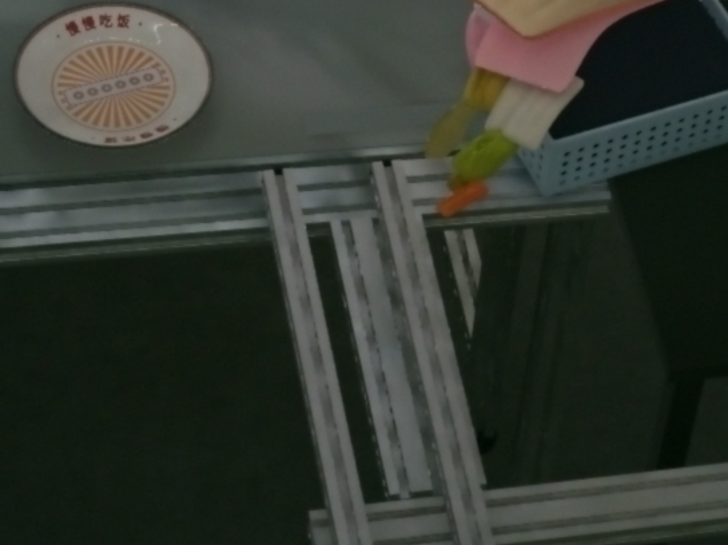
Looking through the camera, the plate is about 10 feet away.
